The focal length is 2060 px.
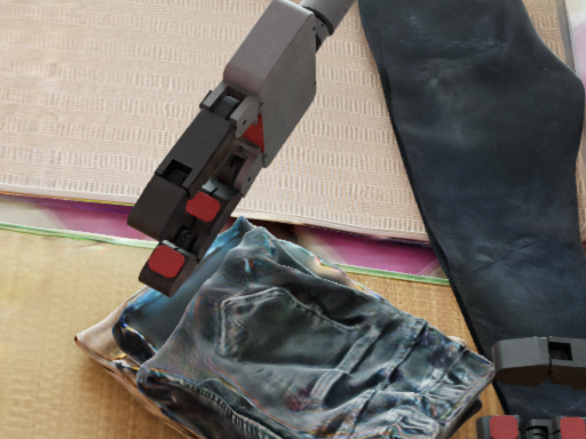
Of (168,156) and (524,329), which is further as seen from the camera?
(524,329)

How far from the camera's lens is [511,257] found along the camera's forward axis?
2.434m

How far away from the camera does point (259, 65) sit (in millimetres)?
2107

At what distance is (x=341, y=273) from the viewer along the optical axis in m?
2.276

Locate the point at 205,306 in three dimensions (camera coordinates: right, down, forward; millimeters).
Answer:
(-91, 91, 2144)

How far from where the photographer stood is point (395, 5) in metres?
2.761

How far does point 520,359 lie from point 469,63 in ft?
2.279

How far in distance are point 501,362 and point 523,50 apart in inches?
29.39

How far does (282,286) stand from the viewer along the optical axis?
2.198 meters

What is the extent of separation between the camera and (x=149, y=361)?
2.073 meters

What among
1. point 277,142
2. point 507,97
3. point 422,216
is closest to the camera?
point 277,142

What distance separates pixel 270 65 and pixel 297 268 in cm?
24.6

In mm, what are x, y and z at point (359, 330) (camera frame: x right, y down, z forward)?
(71, 118, 2188)

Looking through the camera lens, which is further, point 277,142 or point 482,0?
point 482,0

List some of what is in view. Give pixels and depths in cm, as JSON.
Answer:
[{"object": "folded jeans", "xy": [318, 407], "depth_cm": 207.8}]

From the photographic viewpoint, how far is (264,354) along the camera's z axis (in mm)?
2128

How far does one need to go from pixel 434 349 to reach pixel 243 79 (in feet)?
1.135

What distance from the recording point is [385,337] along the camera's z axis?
2181mm
